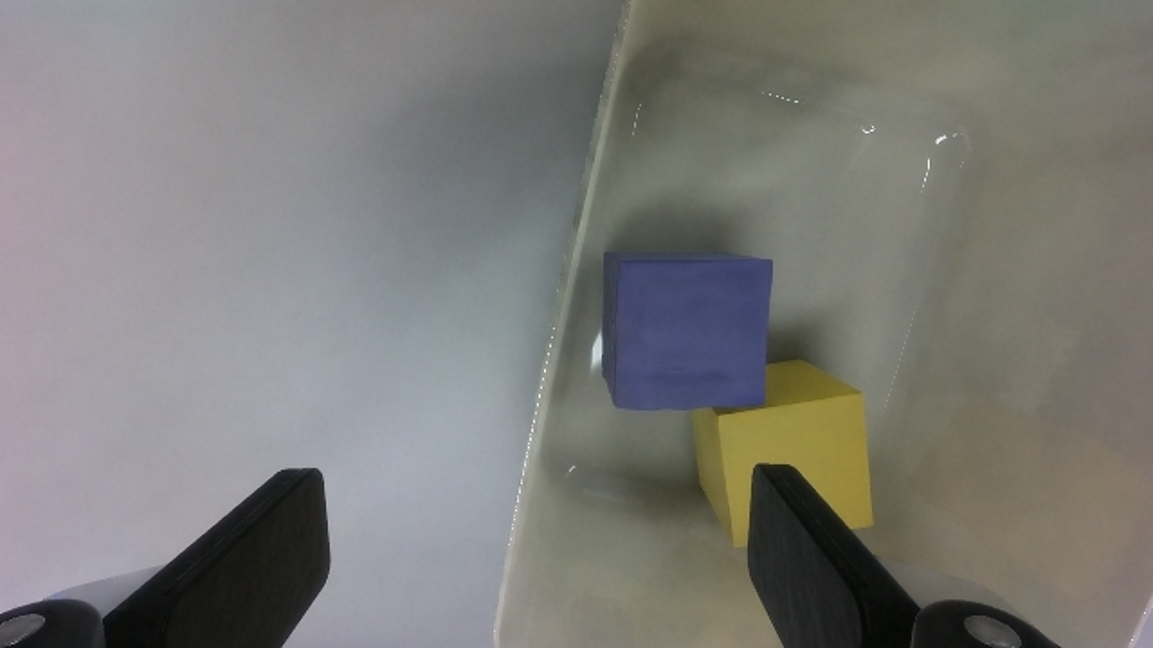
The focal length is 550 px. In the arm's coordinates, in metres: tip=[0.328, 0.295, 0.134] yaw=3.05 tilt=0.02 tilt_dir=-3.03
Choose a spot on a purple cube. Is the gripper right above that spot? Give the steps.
Purple cube: pixel (712, 337)
Spot straight below the gripper: (551, 375)
Offset right in the image ≈ 0.064 m
Offset up in the image ≈ 0.007 m
Image right, in the arm's axes = (cos(yaw), sin(yaw)) = (cos(3.05), sin(3.05)) = (-0.996, 0.091)
Image up, in the arm's axes = (-sin(yaw), cos(yaw)) = (-0.091, -0.996)
Move = offset right × image right + offset up × image up = 0.064 × (-0.996, 0.091) + 0.007 × (-0.091, -0.996) = (-0.064, -0.001) m
Goal = tip + move = (0.328, 0.295) + (-0.064, -0.001) = (0.264, 0.294) m
Length of the move = √((-0.064)² + (-0.001)²) = 0.064 m
Lined up (within 0.02 m)? 0.064 ≥ 0.02, so no
